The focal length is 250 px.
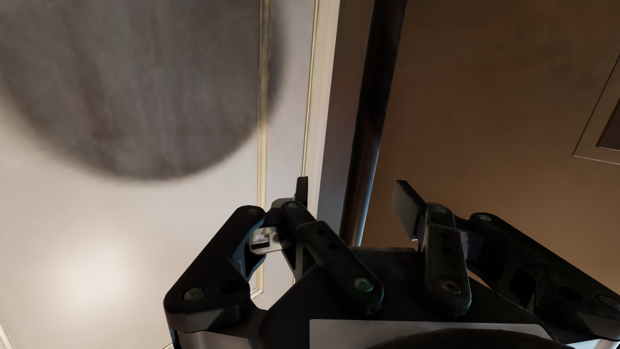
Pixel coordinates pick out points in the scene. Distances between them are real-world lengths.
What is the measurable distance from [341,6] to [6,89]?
53.0cm

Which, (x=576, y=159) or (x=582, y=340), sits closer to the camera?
(x=582, y=340)

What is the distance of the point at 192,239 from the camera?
0.448 metres

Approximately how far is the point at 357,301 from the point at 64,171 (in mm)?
374

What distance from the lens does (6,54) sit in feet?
0.786

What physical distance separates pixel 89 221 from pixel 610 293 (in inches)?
17.80

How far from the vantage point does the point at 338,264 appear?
8.1 centimetres

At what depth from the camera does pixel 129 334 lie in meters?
0.414

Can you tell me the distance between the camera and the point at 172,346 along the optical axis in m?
0.481

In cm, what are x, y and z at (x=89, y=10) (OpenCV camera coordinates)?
(-23.4, -17.4, 27.1)

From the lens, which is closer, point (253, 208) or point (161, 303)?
point (253, 208)

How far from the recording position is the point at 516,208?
0.536 meters

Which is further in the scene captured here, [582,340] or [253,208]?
[253,208]

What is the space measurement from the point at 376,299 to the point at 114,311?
0.477 metres

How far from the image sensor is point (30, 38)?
0.811 ft

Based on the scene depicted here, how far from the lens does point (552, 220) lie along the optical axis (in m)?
0.501

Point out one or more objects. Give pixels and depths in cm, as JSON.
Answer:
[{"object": "floor lamp", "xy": [387, 33], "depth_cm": 12.1}]

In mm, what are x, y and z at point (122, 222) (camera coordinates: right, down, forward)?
(-262, 67, 357)
